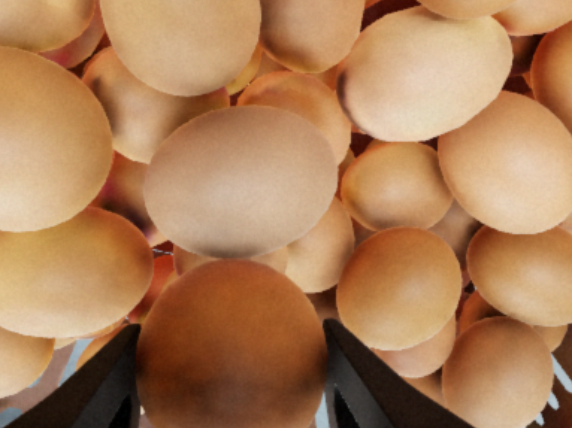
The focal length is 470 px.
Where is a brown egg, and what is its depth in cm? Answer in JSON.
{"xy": [242, 379], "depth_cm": 7.9}
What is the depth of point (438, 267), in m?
0.159
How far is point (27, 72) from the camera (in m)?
0.102
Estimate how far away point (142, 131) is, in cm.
13.2
